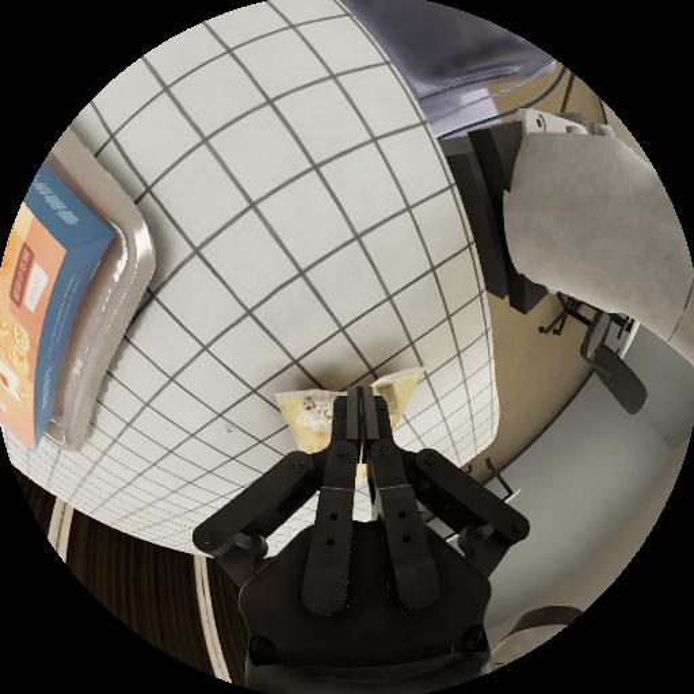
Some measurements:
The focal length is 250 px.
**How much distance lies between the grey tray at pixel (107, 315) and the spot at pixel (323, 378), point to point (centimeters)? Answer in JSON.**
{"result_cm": 15}

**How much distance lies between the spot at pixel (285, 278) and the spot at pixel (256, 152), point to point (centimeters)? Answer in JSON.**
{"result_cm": 7}

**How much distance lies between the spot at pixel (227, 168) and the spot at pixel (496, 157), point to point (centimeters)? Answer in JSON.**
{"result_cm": 17}

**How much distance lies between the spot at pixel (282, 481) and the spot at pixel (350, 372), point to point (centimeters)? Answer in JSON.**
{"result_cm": 11}

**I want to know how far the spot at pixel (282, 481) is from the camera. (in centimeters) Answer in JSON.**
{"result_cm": 8}

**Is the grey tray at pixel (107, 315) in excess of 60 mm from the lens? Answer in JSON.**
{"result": true}

